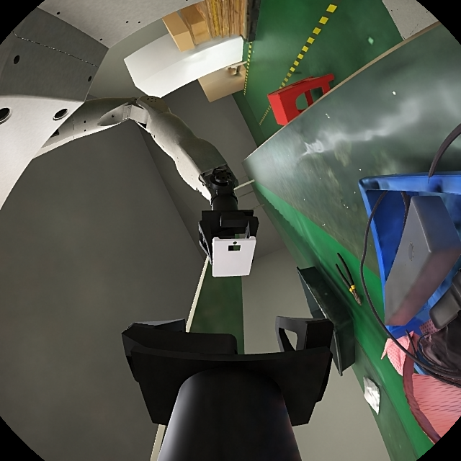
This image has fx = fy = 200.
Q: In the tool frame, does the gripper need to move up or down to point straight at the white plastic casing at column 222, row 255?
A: Up
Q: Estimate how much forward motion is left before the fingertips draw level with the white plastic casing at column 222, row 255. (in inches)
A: Approx. 5.8 in
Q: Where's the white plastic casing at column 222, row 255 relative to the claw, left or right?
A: Left
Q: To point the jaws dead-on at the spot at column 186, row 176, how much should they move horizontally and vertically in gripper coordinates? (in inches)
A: Left 4.6 in; up 9.0 in
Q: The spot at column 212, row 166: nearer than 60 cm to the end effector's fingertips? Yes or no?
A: Yes
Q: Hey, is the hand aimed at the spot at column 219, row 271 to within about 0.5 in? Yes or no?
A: No
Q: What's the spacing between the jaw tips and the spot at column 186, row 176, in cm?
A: Approx. 41.9 cm
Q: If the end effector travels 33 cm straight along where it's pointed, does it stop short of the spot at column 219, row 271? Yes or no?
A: No
